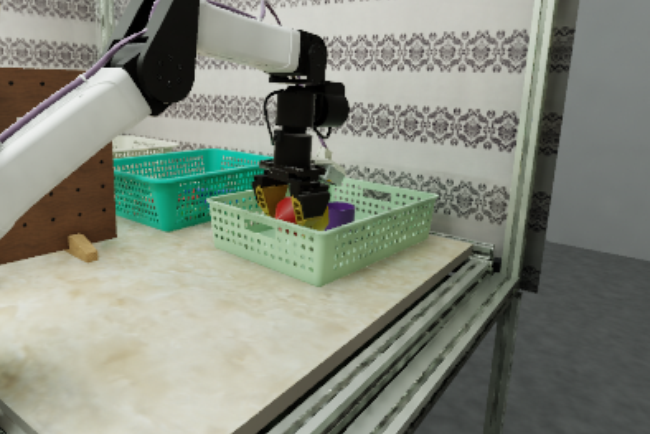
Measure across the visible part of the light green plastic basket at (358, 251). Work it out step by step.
Real size ≈ 37.9 cm
Edges: (214, 246), (432, 220)
Apparent size = √((432 − 214)² + (246 − 220)²) = 220 px
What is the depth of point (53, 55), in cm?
135.0
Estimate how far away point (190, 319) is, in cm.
56.0
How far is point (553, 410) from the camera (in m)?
1.624
